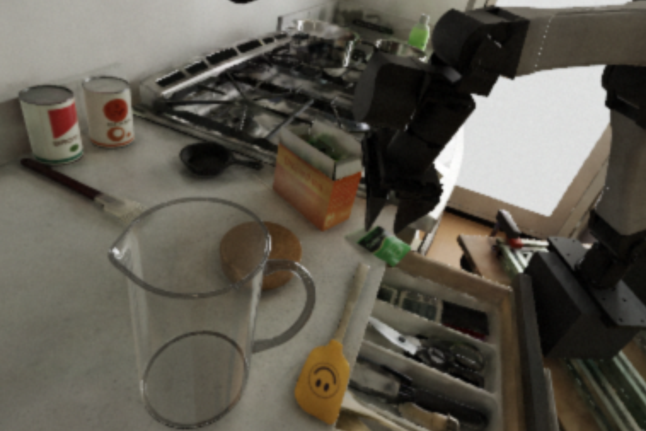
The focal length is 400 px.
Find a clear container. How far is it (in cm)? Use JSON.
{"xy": [208, 268], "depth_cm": 40.9}
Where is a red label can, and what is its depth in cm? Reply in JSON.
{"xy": [58, 116], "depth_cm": 61.9}
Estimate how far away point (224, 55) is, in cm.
108.1
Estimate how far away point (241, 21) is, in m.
1.21
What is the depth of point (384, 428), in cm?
55.5
